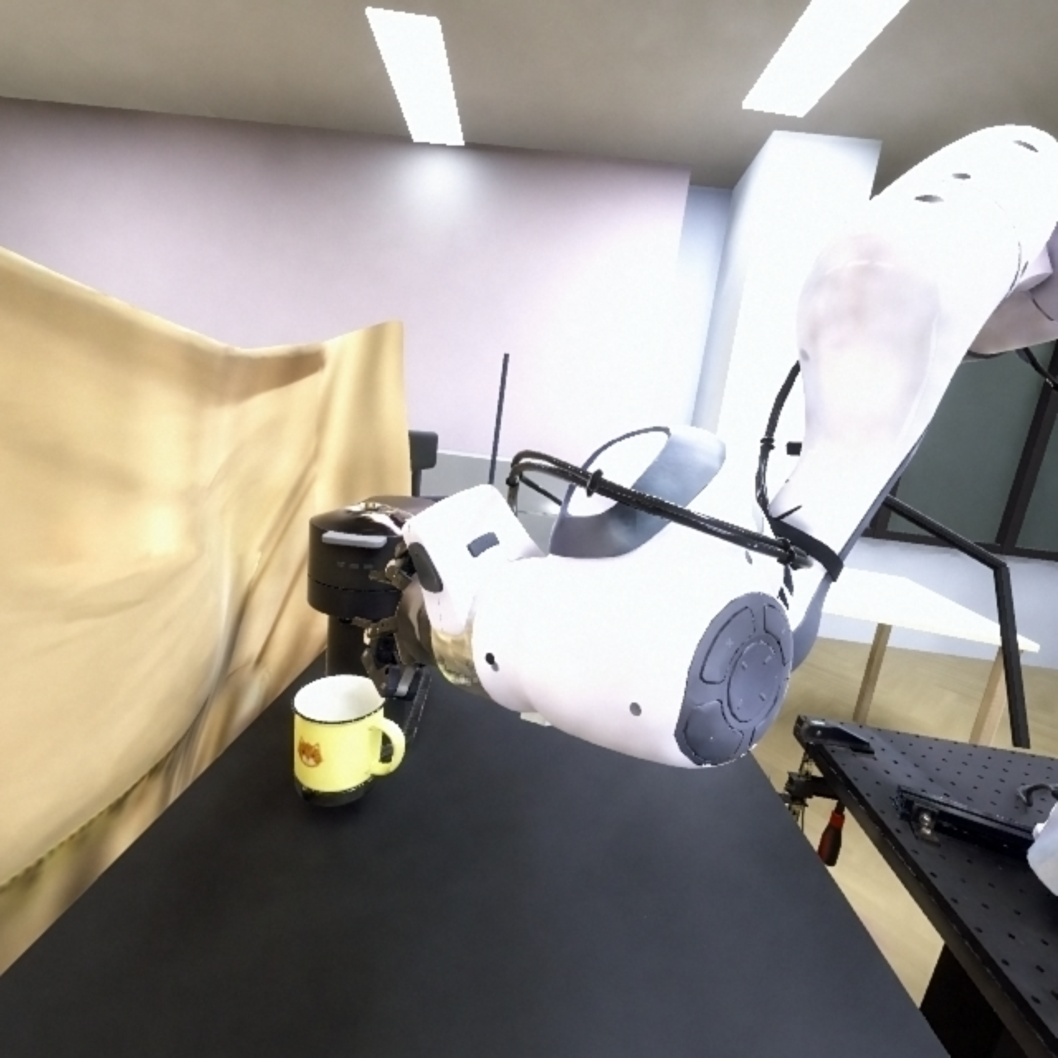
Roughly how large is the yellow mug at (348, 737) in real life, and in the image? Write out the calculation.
Actual size ≈ 11.9 cm
Edge pixels: (345, 674), (351, 788)
Size in the image = √((351 − 345)² + (788 − 674)²) = 114 px
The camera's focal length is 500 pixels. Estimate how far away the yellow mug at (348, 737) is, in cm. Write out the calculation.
Distance = focal length × actual size ÷ size in the image = 500 × 11.9 ÷ 114 = 52.2 cm
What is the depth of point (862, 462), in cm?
33.1
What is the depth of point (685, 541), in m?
0.224
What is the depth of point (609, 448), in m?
0.289
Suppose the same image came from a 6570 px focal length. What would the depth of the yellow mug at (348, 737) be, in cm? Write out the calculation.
Distance = focal length × actual size ÷ size in the image = 6570 × 11.9 ÷ 114 = 685.8 cm
